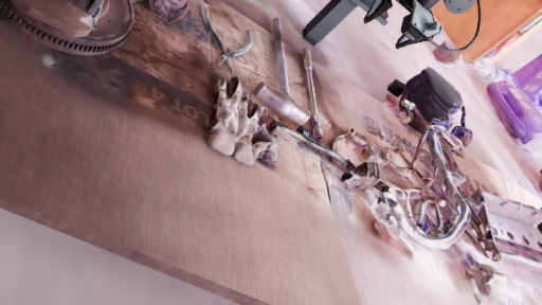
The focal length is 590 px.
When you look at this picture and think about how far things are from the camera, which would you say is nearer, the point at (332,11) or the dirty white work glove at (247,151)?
Going with the dirty white work glove at (247,151).
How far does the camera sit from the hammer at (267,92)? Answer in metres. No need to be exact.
Maybe 1.1 m.
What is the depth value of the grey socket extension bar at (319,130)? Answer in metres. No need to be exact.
Approximately 1.2 m.
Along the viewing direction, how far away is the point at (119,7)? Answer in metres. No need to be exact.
Close to 1.0 m.
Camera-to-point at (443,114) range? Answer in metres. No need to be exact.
Around 1.6 m.
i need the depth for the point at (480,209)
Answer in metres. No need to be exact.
Its depth is about 1.4 m.
